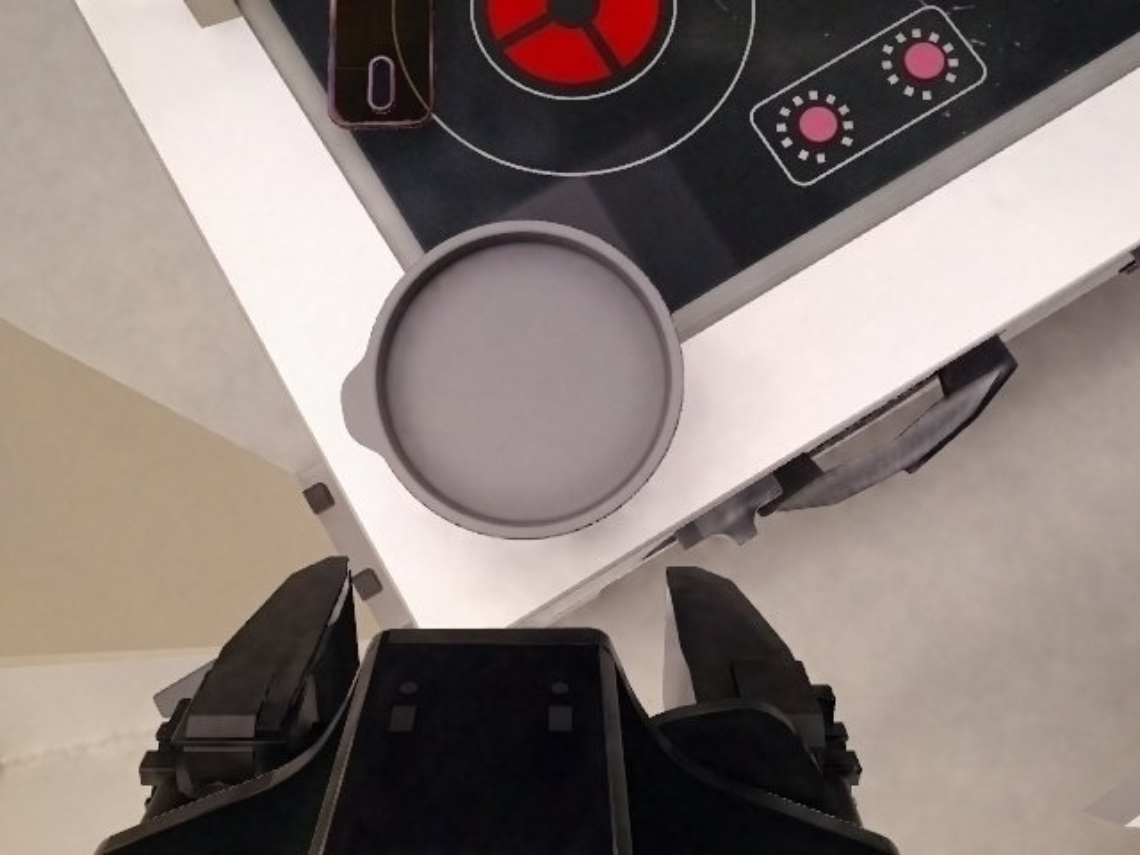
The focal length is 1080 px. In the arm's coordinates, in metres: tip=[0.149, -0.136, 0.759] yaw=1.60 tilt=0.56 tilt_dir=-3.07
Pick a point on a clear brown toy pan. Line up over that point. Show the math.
Clear brown toy pan: pixel (396, 20)
Spot straight below the gripper: (571, 626)
Error right in the image ≈ -0.037 m
Error up in the image ≈ 0.162 m
Image right, in the arm's axes = (cos(yaw), sin(yaw)) = (cos(1.60), sin(1.60)) = (-0.029, 1.000)
Image up, in the arm's axes = (-sin(yaw), cos(yaw)) = (-1.000, -0.029)
Move = error right × image right + error up × image up = -0.037 × (-0.029, 1.000) + 0.162 × (-1.000, -0.029) = (-0.161, -0.042) m
New position = tip + move = (0.149, -0.136) + (-0.161, -0.042) = (-0.012, -0.178) m
Distance to move = √((-0.161)² + (-0.042)²) = 0.166 m
Lined up before moving (within 0.02 m)? 0.166 ≥ 0.02, so no
